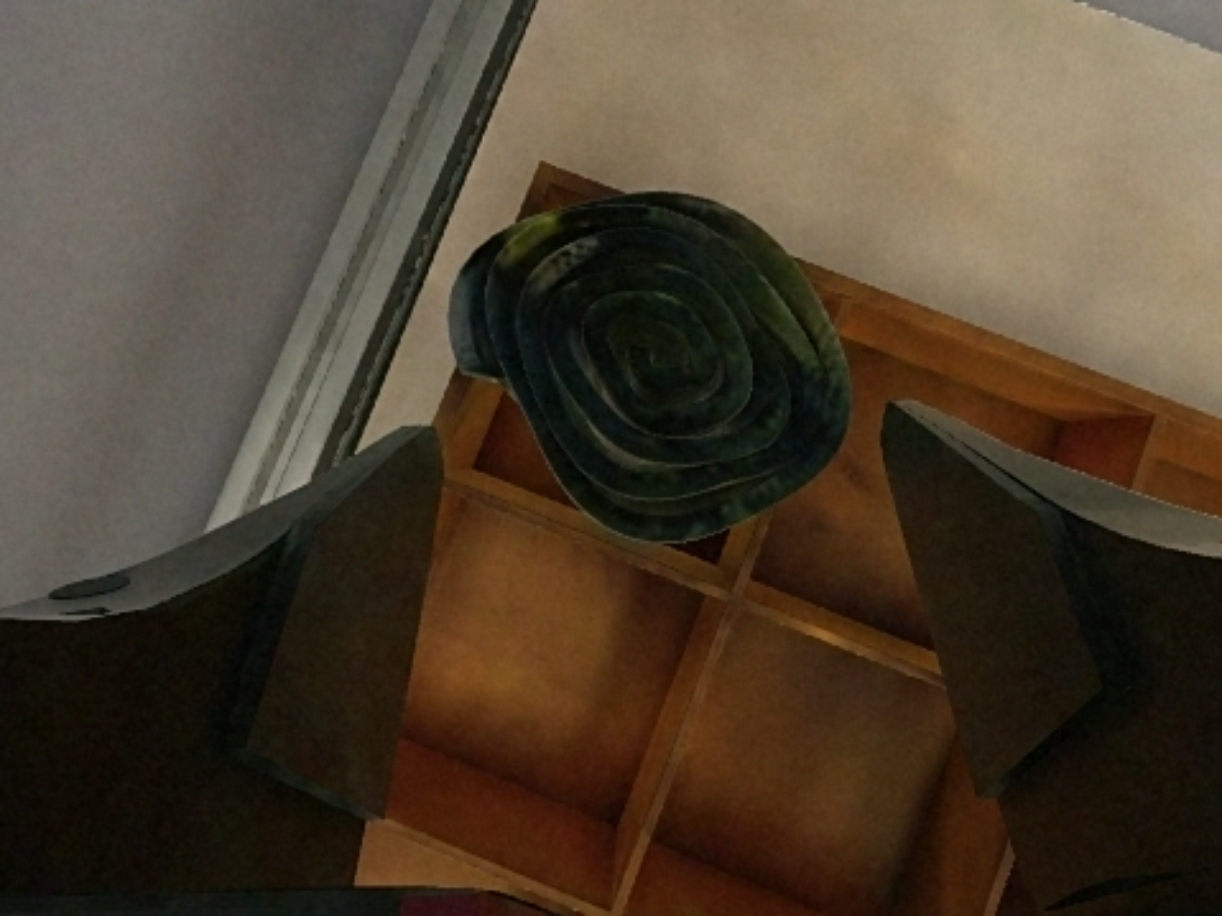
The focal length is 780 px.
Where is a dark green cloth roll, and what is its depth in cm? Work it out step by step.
Position in the image: (570, 299)
Opposite edges: (538, 214), (785, 497)
Size in the image = √((785 − 538)² + (497 − 214)²) = 376 px
True size ≈ 8.4 cm
Depth = focal length × true size / size in the image = 780 × 8.4 / 376 = 17.4 cm
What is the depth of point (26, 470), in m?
0.202
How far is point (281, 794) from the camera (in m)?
0.093
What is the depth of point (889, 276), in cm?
25.1
